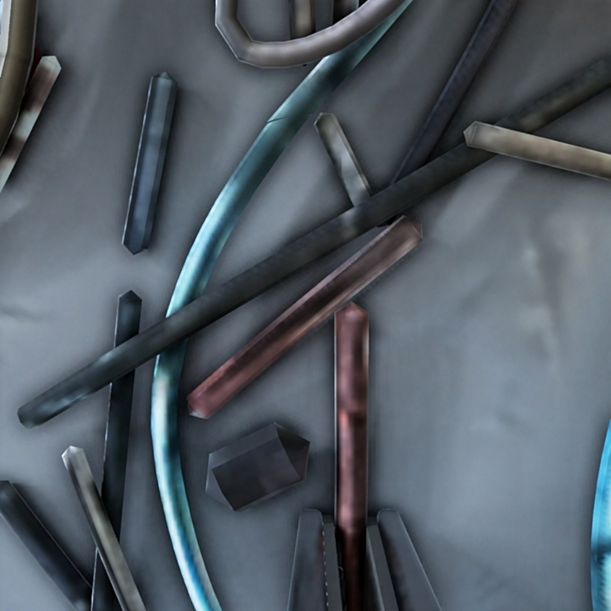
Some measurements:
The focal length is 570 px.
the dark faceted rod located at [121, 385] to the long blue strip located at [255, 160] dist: 4.6 centimetres.
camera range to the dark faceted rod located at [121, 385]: 10.2 centimetres.
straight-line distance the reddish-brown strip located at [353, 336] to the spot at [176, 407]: 3.4 centimetres.
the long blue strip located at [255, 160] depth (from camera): 9.5 centimetres.
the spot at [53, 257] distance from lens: 10.4 centimetres.
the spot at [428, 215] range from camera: 10.3 centimetres.
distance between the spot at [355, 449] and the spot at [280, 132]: 5.7 centimetres.
